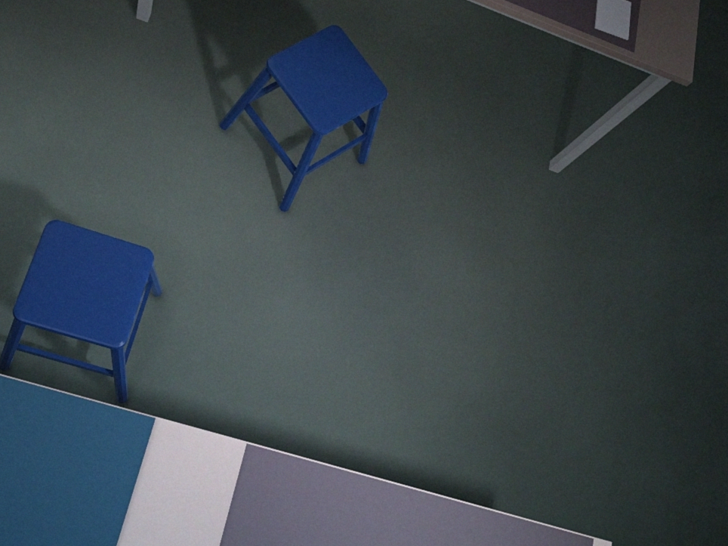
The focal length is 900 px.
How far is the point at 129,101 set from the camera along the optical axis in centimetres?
289.3

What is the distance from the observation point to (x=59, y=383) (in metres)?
2.563

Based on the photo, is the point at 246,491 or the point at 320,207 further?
the point at 320,207

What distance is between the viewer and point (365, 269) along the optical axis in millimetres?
2963

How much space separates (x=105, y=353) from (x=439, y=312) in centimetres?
108.4

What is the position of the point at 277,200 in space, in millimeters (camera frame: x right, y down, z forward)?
(-284, -238, 2944)

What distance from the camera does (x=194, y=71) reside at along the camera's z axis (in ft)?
9.830

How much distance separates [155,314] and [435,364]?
91.0cm

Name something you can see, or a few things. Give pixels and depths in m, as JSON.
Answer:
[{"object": "blue stool", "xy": [328, 63], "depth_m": 2.633}]

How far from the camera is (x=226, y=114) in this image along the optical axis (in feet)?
9.506

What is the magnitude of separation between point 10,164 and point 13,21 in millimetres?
495

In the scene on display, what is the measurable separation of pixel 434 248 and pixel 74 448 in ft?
5.139

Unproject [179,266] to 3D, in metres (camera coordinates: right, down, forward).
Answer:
(-0.572, -0.021, 2.775)

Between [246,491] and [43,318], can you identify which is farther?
[43,318]

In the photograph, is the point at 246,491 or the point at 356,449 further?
the point at 356,449

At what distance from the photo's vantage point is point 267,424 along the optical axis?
8.885 ft

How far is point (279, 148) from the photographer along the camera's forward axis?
277.9 centimetres

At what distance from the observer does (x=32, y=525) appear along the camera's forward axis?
1.746 metres
